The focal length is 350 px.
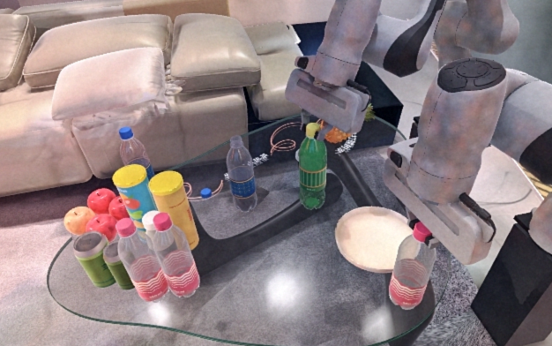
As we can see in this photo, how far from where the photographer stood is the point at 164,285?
737 millimetres

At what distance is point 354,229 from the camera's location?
880 millimetres

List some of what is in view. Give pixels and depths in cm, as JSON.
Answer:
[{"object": "can", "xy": [85, 245], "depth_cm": 73.0}, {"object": "green soda bottle", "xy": [314, 183], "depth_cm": 81.6}, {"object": "clear bottle", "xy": [238, 175], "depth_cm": 86.0}, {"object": "water bottle", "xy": [130, 239], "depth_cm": 64.2}]

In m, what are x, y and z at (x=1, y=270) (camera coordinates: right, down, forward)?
(-1.018, 0.361, 1.312)

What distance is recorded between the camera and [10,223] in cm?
149.8

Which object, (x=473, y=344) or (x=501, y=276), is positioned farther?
(x=473, y=344)

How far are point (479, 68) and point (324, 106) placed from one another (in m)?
0.333

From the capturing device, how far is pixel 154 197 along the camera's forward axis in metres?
0.750

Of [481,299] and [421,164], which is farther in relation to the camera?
[481,299]

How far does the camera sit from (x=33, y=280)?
127.2cm

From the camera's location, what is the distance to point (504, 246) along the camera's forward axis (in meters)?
0.918

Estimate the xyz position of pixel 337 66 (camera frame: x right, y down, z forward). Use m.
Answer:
(0.114, -0.199, 0.662)

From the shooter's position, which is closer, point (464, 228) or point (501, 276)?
point (464, 228)

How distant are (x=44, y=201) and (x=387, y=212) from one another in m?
1.497

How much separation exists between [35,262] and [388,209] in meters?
1.289

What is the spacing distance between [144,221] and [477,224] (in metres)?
0.582

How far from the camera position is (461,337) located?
103.8 centimetres

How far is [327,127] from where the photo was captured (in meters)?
0.720
